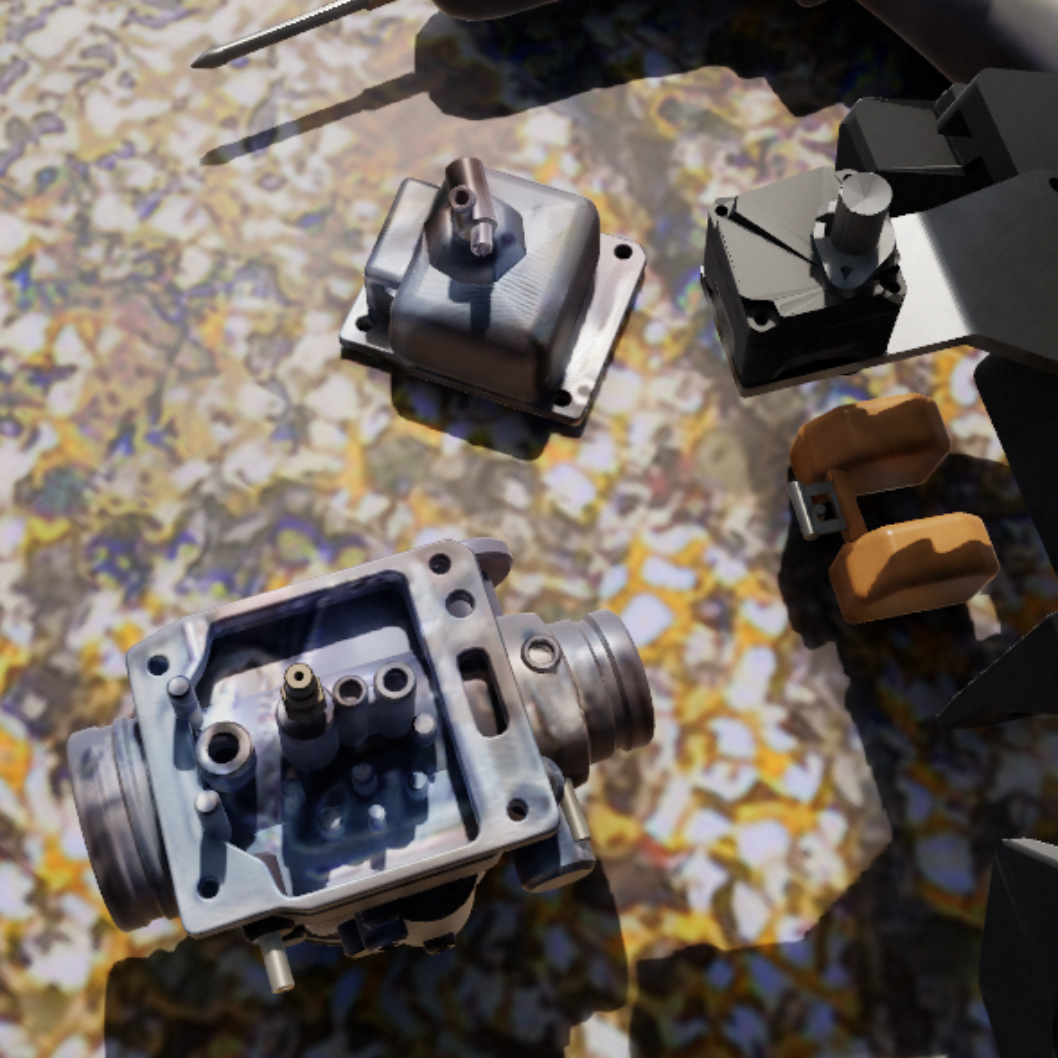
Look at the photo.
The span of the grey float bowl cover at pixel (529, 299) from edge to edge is 6.8 centimetres.
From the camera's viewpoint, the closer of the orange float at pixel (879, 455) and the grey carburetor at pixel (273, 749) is the grey carburetor.
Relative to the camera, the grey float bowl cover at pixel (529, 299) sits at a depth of 37.3 centimetres.
